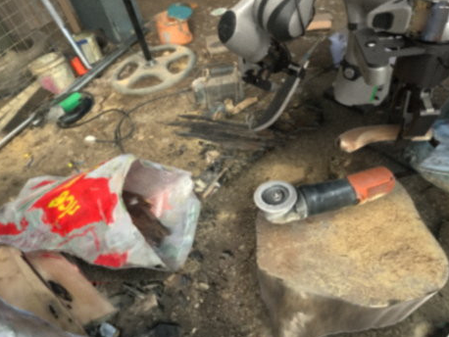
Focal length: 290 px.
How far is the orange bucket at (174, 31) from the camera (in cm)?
156.2
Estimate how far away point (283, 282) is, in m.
0.504
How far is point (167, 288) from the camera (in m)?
0.711
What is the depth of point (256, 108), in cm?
111.0
